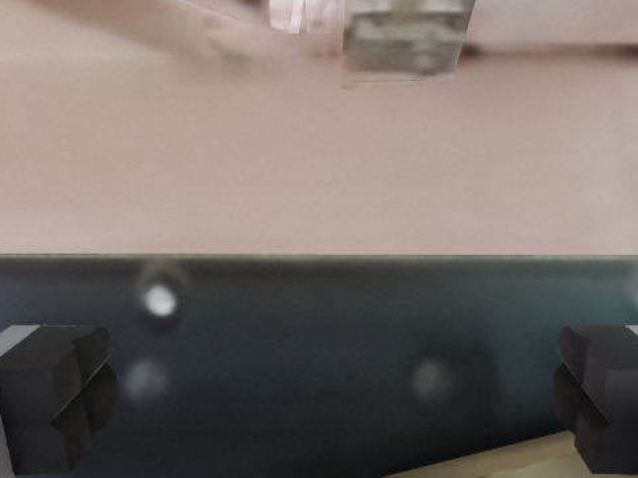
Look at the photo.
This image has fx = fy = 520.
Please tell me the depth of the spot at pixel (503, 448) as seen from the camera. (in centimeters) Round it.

12 cm

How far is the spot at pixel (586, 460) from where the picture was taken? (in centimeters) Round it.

8 cm

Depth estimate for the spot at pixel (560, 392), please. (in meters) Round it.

0.09 m

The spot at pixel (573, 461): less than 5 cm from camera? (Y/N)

N

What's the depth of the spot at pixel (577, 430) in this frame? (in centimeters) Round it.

8 cm

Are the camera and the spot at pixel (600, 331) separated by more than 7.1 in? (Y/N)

N

